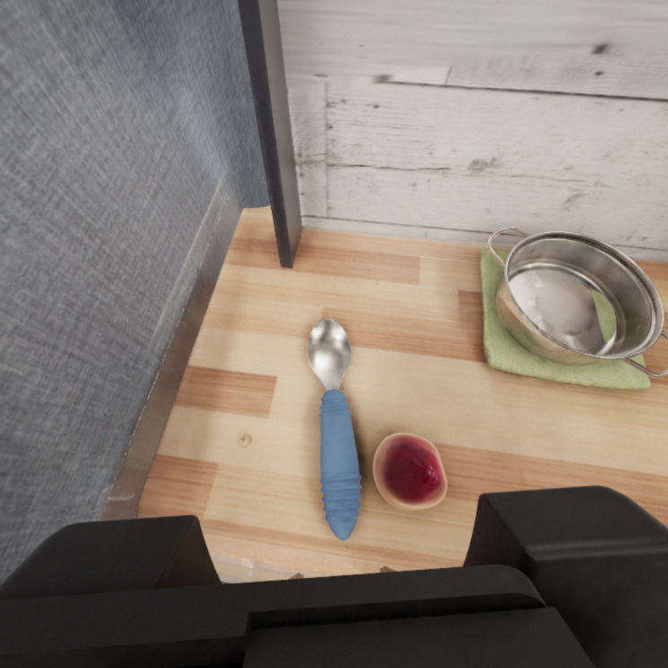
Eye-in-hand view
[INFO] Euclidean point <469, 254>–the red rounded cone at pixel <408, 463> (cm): 19.1
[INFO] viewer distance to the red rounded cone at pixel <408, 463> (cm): 17.1
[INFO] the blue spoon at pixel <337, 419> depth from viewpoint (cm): 20.4
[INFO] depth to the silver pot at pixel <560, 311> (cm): 24.7
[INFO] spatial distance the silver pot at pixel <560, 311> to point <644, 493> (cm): 12.3
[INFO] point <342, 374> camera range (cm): 22.9
